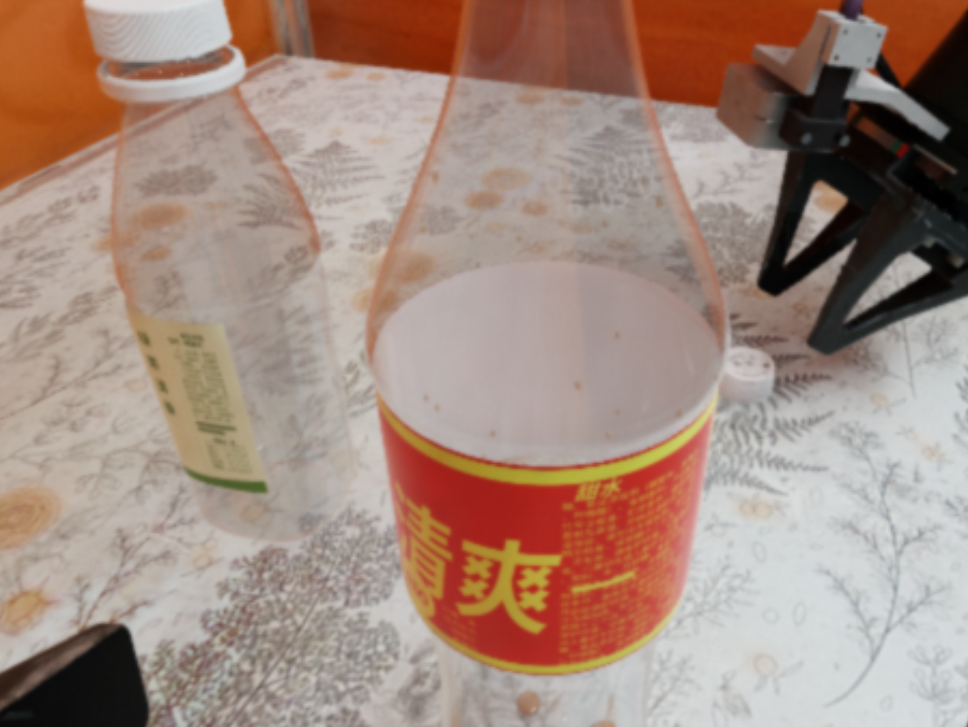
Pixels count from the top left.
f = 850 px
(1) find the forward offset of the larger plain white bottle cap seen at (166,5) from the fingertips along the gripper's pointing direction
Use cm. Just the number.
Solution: 18.5
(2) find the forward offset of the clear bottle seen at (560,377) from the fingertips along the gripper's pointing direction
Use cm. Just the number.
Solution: 5.6
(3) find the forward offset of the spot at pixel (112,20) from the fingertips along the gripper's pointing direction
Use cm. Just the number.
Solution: 18.2
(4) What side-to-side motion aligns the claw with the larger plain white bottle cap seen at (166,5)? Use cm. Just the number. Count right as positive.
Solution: -11.2
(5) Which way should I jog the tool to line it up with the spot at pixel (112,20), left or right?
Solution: left
